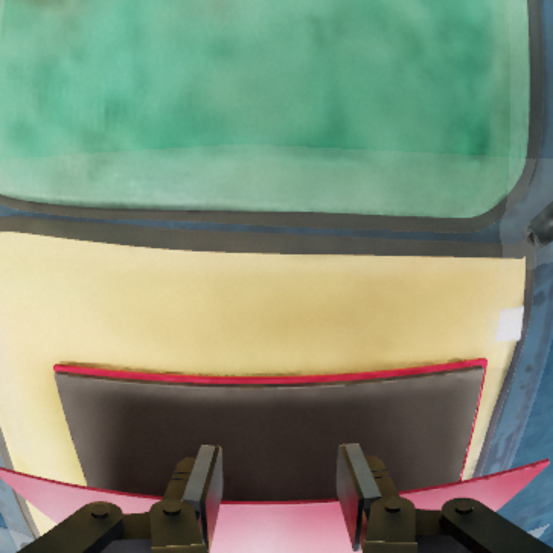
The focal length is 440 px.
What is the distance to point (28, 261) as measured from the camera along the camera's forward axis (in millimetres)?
195

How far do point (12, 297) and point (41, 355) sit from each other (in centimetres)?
3.4

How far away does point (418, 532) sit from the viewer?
103 mm

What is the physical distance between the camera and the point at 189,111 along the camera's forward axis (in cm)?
17.3

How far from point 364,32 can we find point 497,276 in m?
0.13

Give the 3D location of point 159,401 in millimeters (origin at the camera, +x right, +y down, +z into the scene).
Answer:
(-56, 63, 208)

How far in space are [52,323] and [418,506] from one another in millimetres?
187

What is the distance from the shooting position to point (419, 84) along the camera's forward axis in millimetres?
170

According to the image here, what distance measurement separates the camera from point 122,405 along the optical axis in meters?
0.21

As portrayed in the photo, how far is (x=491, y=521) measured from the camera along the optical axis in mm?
95

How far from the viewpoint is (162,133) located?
17.6cm

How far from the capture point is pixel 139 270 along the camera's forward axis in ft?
0.65

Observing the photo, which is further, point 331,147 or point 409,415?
point 409,415

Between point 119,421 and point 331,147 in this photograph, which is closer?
point 331,147

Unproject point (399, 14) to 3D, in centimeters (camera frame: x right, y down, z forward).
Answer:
(5.5, -11.0, 16.0)

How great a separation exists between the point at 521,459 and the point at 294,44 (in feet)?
0.93

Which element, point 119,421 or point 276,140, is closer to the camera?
point 276,140
